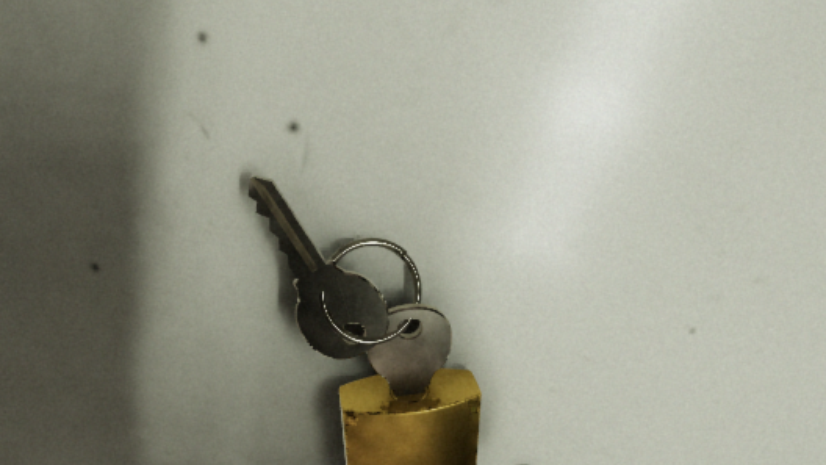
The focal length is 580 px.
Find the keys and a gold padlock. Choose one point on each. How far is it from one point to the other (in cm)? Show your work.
Keys: pixel (319, 301), depth ≈ 9.1 cm
Gold padlock: pixel (384, 429), depth ≈ 9.9 cm
Offset in the image plane ≈ 2.4 cm
Depth offset = 9.9 − 9.1 = 0.8 cm
Distance = √(offset in the image plane² + depth offset²) = √(2.4² + 0.8²) = 2.5 cm
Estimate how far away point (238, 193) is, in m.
0.091
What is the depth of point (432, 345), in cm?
9.7
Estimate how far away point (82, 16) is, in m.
0.078
